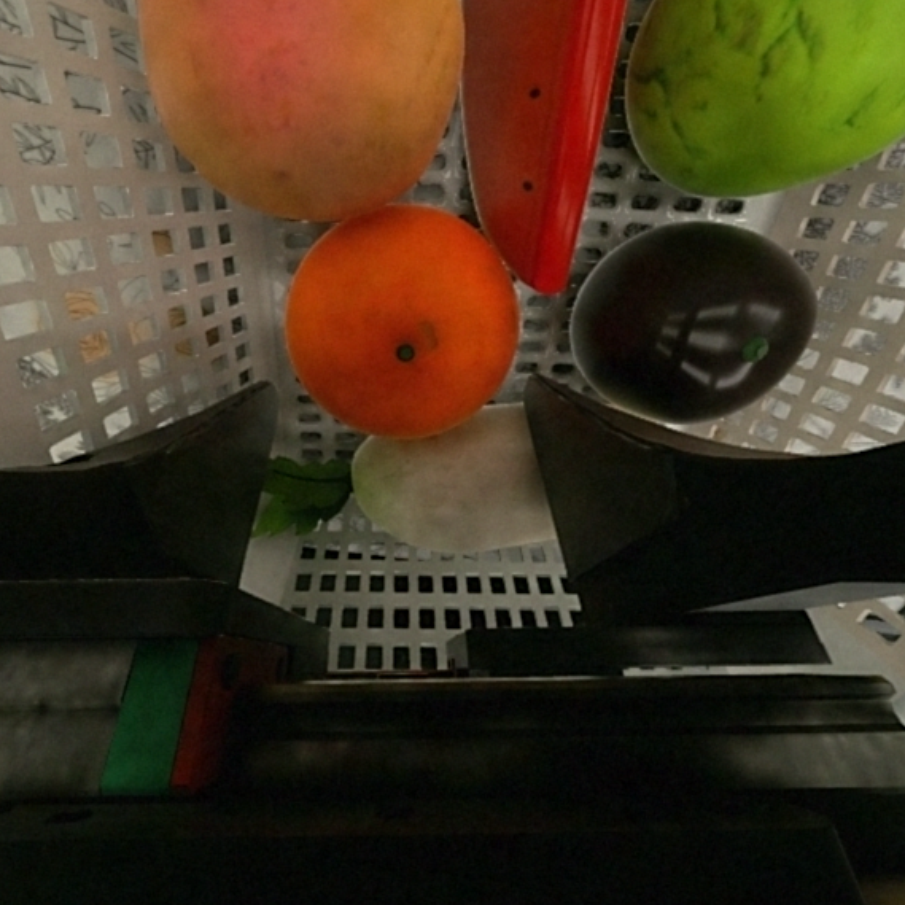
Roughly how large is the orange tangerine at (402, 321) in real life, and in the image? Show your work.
Physical size ≈ 6.9 cm
Endpoints: (319, 405), (484, 239)
Size in pixels = √((484 - 319)² + (405 - 239)²) = 234 px
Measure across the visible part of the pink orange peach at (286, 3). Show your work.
Physical size ≈ 6.2 cm
Endpoints: (136, 3), (460, 3)
Size in pixels = 460 - 136 = 324 px
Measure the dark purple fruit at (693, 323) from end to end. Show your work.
Physical size ≈ 5.9 cm
Endpoints: (617, 246), (764, 394)
Size in pixels = √((764 - 617)² + (394 - 246)²) = 209 px
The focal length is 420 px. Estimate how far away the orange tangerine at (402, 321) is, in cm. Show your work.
Distance from the camera = focal length · physical size / size in pixels = 420 · 6.9 / 234 = 12.4 cm
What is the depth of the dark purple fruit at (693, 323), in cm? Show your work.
Distance from the camera = focal length · physical size / size in pixels = 420 · 5.9 / 209 = 11.9 cm
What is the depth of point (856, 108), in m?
0.09
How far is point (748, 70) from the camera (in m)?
0.09
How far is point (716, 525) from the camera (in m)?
0.07
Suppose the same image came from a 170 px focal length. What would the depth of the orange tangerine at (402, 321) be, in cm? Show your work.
Distance from the camera = focal length · physical size / size in pixels = 170 · 6.9 / 234 = 5.0 cm
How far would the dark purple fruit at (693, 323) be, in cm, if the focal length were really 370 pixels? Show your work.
Distance from the camera = focal length · physical size / size in pixels = 370 · 5.9 / 209 = 10.4 cm
